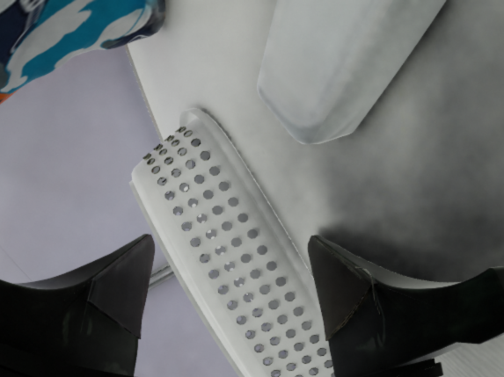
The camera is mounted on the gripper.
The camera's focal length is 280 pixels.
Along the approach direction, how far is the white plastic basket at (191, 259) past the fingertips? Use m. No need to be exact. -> 0.02 metres
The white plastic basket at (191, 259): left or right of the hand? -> left
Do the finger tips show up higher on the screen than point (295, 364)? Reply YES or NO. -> YES
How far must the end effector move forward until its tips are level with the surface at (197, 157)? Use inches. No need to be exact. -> 3 inches
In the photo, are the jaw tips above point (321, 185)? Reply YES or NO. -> NO
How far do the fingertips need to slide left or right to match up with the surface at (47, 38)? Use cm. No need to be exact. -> left 11 centimetres
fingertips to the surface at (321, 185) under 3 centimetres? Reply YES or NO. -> NO
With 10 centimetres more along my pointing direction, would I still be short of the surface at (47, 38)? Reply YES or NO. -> NO
